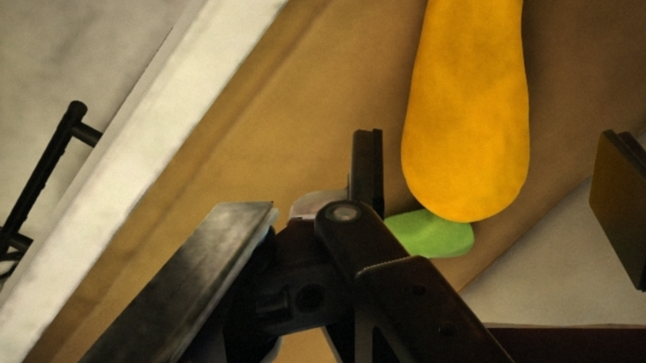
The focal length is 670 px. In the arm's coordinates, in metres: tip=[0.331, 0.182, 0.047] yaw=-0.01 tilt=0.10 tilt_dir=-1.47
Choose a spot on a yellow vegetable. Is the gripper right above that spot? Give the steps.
Yellow vegetable: pixel (483, 112)
Spot straight below the gripper: (470, 104)
Gap right in the image: about 0.004 m
Gap up in the image: about -0.003 m
Image right, in the arm's axes = (cos(yaw), sin(yaw)) = (cos(-0.01), sin(-0.01)) = (1.000, -0.010)
Image up, in the arm's axes = (-sin(yaw), cos(yaw)) = (0.010, 1.000)
Move = gap right * image right + gap up * image up = 0.004 * (1.000, -0.010) + (-0.003) * (0.010, 1.000) = (0.004, -0.003) m
Target = tip + move = (0.331, 0.182) + (0.004, -0.003) = (0.335, 0.179) m
Distance to move = sqrt(0.004^2 + (-0.003)^2) = 0.005 m
Lined up (within 0.02 m)? 0.005 < 0.02, so yes
